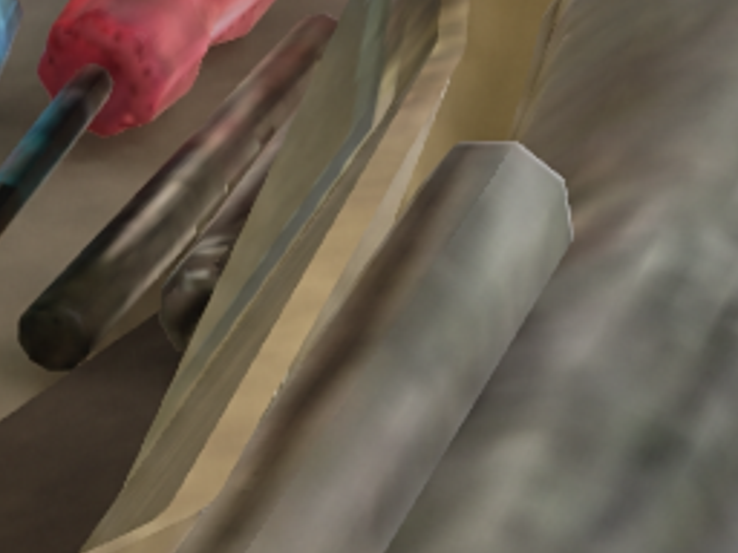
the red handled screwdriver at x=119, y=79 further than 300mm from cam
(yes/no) Yes
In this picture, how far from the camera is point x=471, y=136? 453mm
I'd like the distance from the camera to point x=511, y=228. 325mm
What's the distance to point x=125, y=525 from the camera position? 292mm
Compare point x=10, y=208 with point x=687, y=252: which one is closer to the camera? Point x=687, y=252
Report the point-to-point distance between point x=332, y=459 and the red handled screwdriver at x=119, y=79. 272mm
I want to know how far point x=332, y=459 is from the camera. 292mm
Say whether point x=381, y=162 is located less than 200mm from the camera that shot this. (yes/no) No
